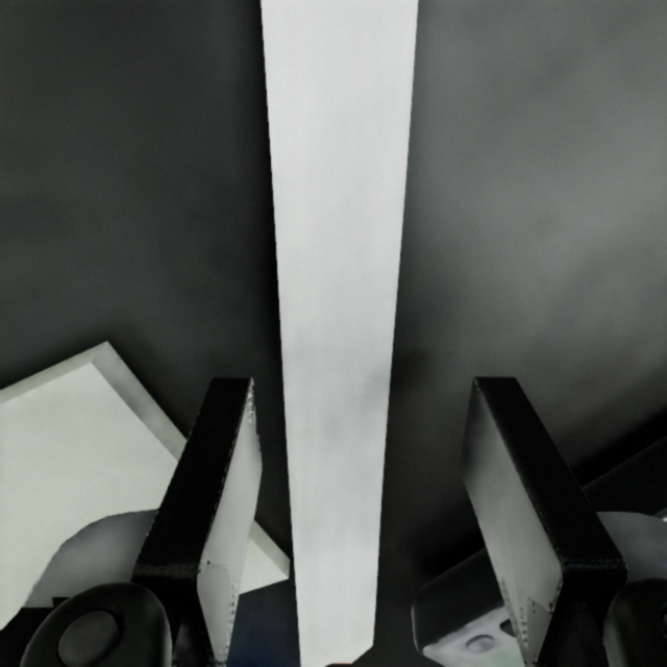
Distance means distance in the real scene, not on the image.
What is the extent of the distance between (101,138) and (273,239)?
0.106 feet

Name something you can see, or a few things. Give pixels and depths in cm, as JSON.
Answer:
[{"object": "long white strip", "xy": [336, 492], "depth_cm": 11.3}]

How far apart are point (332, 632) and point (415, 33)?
150 millimetres

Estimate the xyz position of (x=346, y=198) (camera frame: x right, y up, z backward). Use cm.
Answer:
(0.2, 2.2, -7.9)

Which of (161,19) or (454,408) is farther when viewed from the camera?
(454,408)

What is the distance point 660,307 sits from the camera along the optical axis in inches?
3.80

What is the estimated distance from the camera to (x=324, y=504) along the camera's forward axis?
0.11m

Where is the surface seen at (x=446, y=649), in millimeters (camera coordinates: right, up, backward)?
(28, -79, -121)

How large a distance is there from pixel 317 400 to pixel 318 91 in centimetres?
5.6

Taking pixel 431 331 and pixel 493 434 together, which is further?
pixel 431 331

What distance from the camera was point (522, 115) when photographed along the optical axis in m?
0.08

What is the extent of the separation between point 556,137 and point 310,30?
44 millimetres

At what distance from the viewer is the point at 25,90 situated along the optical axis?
0.08 m

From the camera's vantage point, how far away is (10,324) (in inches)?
3.80

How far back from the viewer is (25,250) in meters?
0.09

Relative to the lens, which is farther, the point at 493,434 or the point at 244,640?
the point at 244,640

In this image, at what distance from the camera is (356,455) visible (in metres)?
0.11

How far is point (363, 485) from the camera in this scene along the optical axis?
0.373 ft
